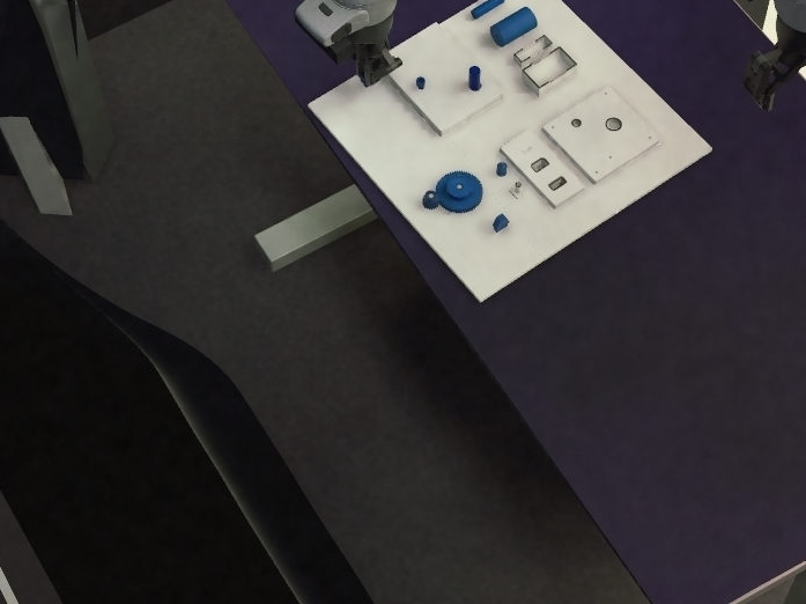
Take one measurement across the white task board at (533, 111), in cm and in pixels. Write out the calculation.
True size: about 38.4 cm
Opposite edges: (393, 204), (618, 56)
Size in pixels = sqrt((618 - 393)^2 + (204 - 56)^2) = 269 px
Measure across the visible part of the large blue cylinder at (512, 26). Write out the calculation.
True size: about 6.5 cm
Opposite edges: (492, 39), (534, 14)
Size in pixels = sqrt((534 - 492)^2 + (39 - 14)^2) = 49 px
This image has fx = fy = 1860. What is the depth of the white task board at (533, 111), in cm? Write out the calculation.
Distance = focal length * true size / size in pixels = 1860 * 38.4 / 269 = 265.5 cm
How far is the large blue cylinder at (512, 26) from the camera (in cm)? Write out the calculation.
Distance = focal length * true size / size in pixels = 1860 * 6.5 / 49 = 246.7 cm
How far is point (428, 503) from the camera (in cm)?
314.5
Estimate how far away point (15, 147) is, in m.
3.469
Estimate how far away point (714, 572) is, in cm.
216.5
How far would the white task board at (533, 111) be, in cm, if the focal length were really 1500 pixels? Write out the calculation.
Distance = focal length * true size / size in pixels = 1500 * 38.4 / 269 = 214.1 cm
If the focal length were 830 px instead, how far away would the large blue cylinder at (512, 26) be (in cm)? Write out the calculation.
Distance = focal length * true size / size in pixels = 830 * 6.5 / 49 = 110.1 cm
